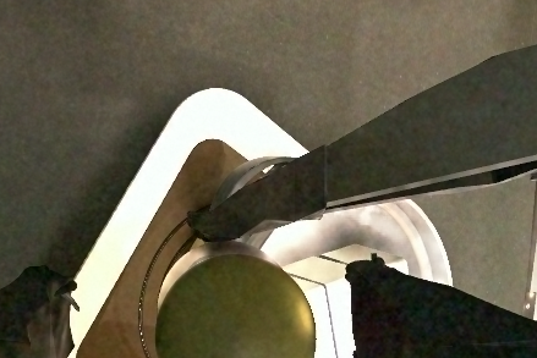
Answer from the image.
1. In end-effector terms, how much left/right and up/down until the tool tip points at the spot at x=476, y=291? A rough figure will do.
Move the gripper 7 inches to the right and 8 inches down.
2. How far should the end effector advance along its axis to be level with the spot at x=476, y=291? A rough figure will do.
Roughly 10 inches.
